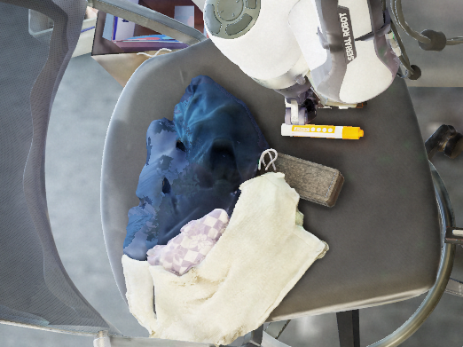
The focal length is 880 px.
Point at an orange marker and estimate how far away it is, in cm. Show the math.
Location: (286, 129)
Opposite edges: (281, 129), (341, 132)
Apparent size = √((341 - 281)² + (132 - 129)²) = 60 px
Real size ≈ 9.2 cm
Distance = focal length · real size / apparent size = 880 · 9.2 / 60 = 134.9 cm
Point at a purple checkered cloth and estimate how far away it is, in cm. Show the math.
Location: (208, 233)
Opposite edges: (160, 266), (230, 218)
Apparent size = √((230 - 160)² + (266 - 218)²) = 85 px
Real size ≈ 11.4 cm
Distance = focal length · real size / apparent size = 880 · 11.4 / 85 = 118.0 cm
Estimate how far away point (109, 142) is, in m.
1.433
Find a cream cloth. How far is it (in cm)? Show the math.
Location: (236, 264)
Opposite edges: (140, 324), (302, 226)
Apparent size = √((302 - 140)² + (324 - 226)²) = 189 px
Real size ≈ 26.5 cm
Distance = focal length · real size / apparent size = 880 · 26.5 / 189 = 123.4 cm
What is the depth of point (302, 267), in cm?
122.4
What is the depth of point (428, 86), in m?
2.068
